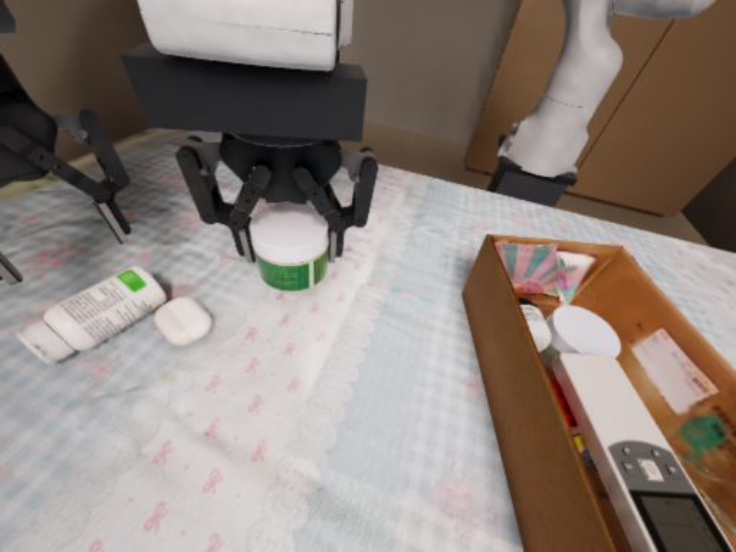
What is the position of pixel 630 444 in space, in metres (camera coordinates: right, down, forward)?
(0.190, 0.122, 0.215)

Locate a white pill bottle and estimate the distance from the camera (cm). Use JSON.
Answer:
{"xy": [71, 322], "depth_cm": 26.0}

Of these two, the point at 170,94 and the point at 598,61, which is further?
the point at 598,61

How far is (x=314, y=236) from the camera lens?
0.823 feet

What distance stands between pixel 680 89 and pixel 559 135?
1.330 metres

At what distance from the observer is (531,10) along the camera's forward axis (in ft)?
4.296

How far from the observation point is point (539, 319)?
300 millimetres

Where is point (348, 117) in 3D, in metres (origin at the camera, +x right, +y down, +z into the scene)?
(-0.009, -0.070, 0.130)

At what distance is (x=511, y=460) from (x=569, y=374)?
0.286ft

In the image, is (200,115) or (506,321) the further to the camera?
(506,321)

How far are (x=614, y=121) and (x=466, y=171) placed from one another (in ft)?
2.407

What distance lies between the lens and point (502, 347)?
0.272m

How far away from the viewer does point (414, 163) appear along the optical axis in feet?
6.206

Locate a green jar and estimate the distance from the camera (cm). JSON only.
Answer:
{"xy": [289, 282], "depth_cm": 26.4}

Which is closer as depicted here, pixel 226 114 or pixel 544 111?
pixel 226 114

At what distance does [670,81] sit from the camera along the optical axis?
1.323m

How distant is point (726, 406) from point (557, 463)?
162 mm

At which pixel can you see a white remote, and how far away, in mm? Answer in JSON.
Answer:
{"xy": [601, 404], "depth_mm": 235}

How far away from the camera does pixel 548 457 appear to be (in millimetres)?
198

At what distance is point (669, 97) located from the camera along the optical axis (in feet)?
4.453
